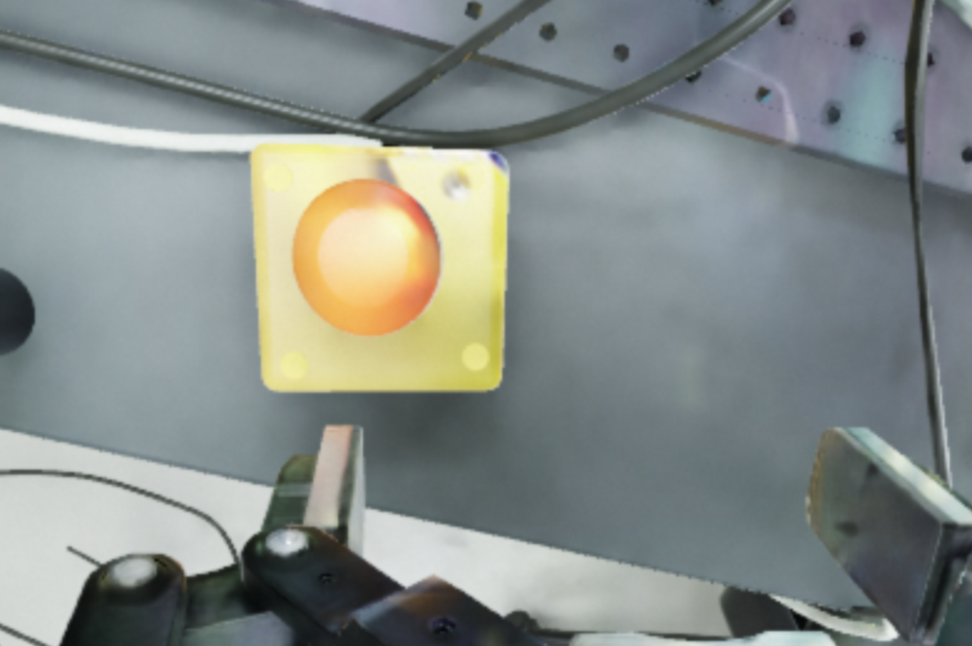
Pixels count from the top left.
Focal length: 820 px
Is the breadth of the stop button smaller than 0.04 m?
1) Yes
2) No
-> 2
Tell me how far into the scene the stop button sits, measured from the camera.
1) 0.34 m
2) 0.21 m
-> 2
